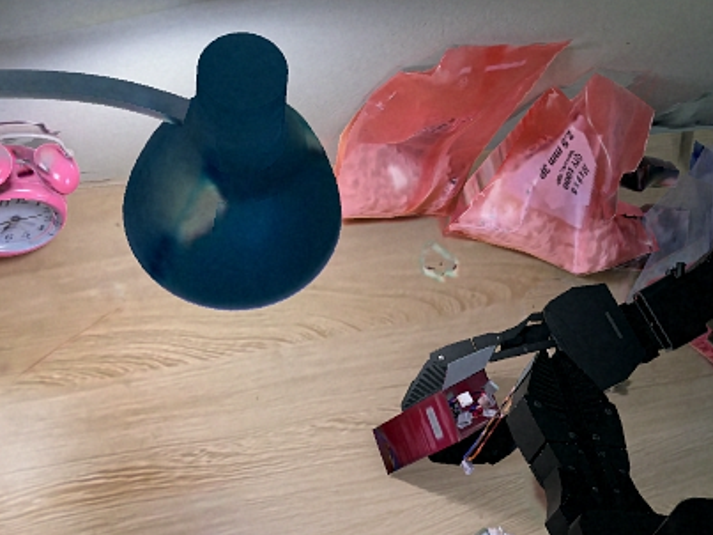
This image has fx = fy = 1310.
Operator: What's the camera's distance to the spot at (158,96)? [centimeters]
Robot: 64.6 cm
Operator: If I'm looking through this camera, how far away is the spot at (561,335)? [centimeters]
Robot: 101.3 cm
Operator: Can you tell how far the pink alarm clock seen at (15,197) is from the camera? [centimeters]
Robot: 90.0 cm
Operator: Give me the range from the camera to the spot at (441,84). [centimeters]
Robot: 102.4 cm
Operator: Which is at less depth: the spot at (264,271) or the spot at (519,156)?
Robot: The spot at (264,271)
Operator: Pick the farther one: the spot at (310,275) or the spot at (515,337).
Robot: The spot at (515,337)
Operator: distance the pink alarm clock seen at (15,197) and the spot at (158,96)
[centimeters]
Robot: 29.2 cm
